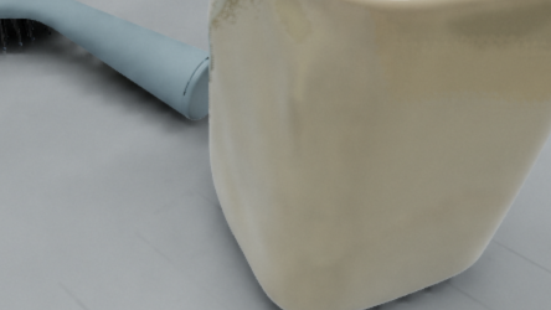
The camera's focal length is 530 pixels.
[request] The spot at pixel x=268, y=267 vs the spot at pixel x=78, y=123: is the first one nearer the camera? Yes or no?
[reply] Yes
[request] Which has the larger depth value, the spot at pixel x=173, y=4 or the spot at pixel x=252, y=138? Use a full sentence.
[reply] Looking at the spot at pixel x=173, y=4 and the spot at pixel x=252, y=138, the one further back is the spot at pixel x=173, y=4.
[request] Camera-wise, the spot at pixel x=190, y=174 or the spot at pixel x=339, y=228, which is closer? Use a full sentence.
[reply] Of the spot at pixel x=190, y=174 and the spot at pixel x=339, y=228, the shallower in depth is the spot at pixel x=339, y=228.
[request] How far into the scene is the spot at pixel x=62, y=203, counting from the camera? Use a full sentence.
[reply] The distance from the camera to the spot at pixel x=62, y=203 is 19.5 cm.
